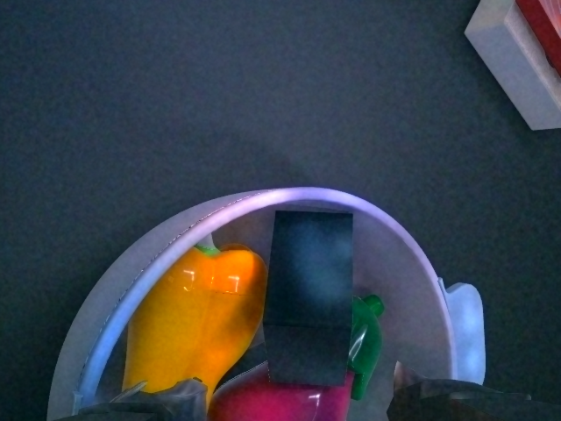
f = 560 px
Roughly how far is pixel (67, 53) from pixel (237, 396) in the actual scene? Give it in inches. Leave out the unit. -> 4.3
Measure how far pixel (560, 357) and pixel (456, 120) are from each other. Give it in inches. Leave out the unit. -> 6.3
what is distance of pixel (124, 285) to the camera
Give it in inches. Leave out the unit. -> 4.7
